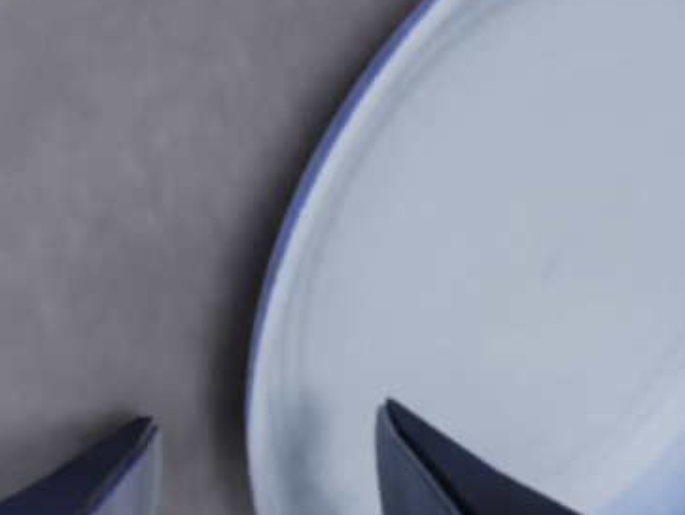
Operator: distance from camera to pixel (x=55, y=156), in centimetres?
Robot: 14.6 centimeters
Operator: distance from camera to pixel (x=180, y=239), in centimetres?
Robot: 16.6 centimeters
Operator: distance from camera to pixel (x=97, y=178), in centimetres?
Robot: 15.2 centimeters
